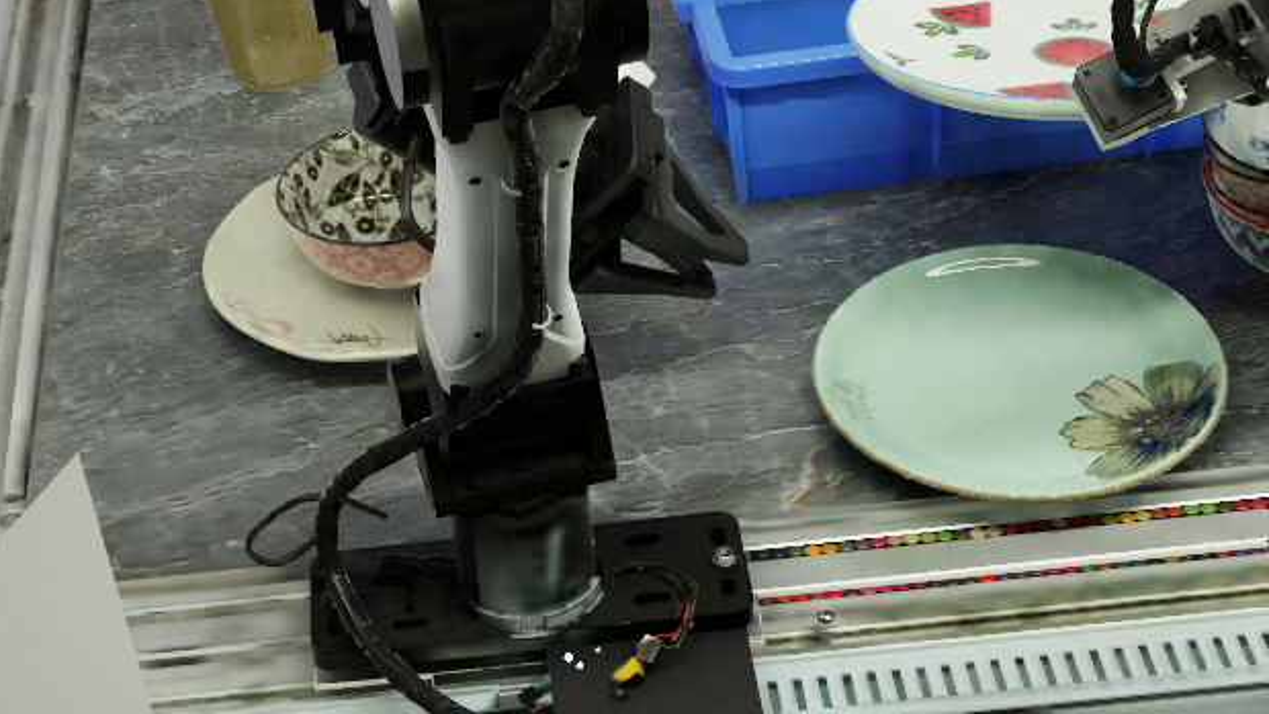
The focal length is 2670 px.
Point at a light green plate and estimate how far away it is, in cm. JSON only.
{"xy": [905, 357], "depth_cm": 134.7}
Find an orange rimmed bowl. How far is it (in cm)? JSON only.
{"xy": [1237, 236], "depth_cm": 135.1}
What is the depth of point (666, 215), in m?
1.247
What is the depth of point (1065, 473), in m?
1.263
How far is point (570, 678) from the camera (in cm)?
118.1
